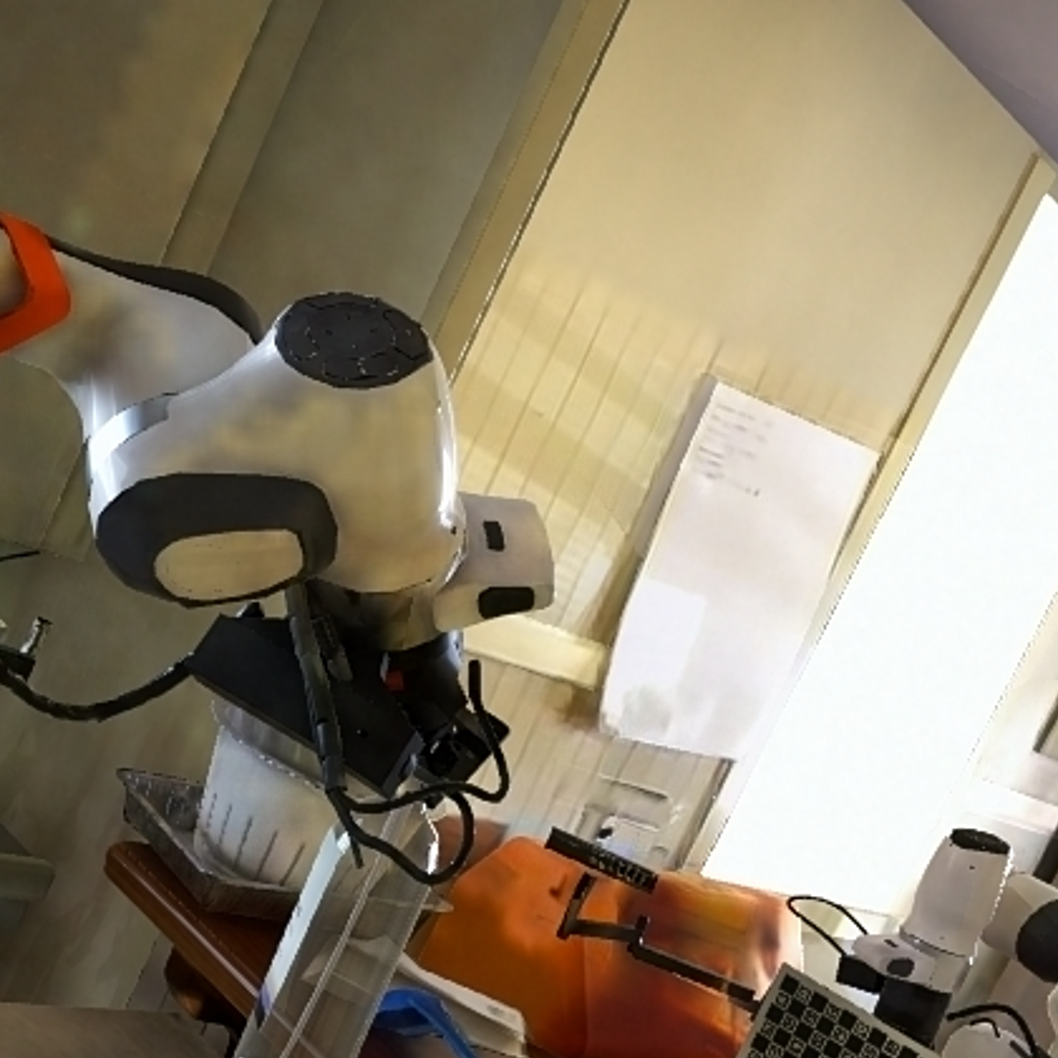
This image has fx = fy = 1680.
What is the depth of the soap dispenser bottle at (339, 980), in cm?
102.6
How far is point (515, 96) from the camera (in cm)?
173.9
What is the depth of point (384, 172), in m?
1.854
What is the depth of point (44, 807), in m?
2.051
